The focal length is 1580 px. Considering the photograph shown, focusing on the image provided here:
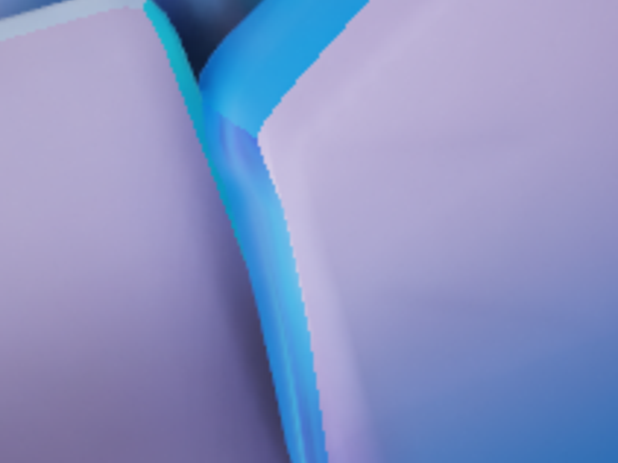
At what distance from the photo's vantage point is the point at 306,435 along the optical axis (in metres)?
0.155

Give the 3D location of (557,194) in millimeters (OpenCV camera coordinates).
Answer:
(21, -3, 140)

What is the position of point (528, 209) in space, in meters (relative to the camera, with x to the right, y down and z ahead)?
(0.019, -0.002, 0.139)

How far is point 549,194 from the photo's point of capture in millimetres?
139

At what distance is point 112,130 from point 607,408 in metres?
0.071

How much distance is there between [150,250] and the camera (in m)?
0.188

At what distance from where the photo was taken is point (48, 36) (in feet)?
0.616

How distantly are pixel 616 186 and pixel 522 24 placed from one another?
0.017 metres

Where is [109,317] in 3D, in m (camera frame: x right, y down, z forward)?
(-0.024, 0.010, 0.187)

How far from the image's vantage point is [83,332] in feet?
0.611

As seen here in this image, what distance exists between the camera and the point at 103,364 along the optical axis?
0.612 ft

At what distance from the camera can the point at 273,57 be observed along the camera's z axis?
165 mm

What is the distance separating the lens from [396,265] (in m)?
0.138

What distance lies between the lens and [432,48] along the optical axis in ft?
0.456
